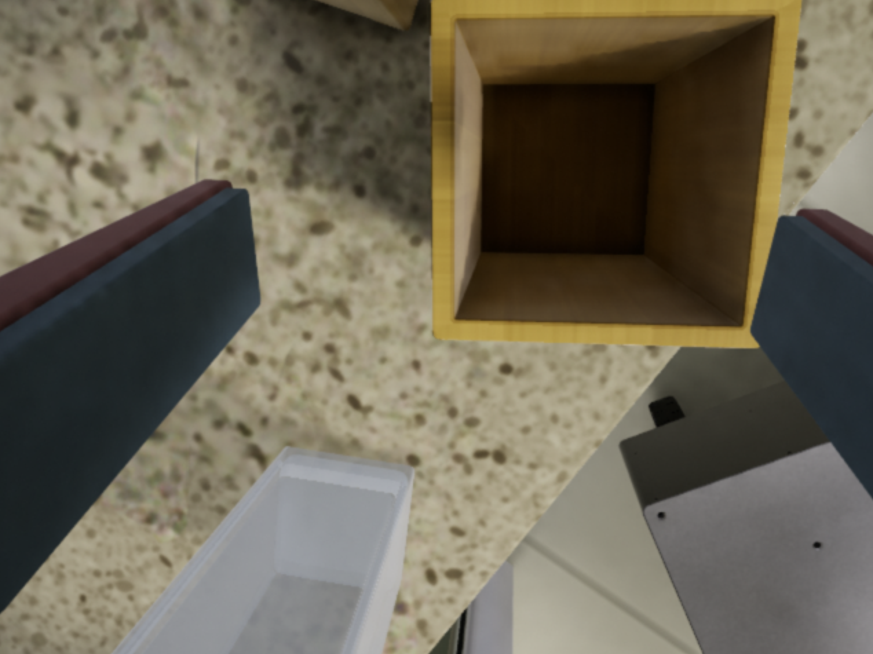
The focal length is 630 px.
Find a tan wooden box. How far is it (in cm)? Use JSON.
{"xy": [584, 178], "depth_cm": 28.3}
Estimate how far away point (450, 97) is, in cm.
15.6
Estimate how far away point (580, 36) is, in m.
0.172
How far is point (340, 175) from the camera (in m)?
0.301
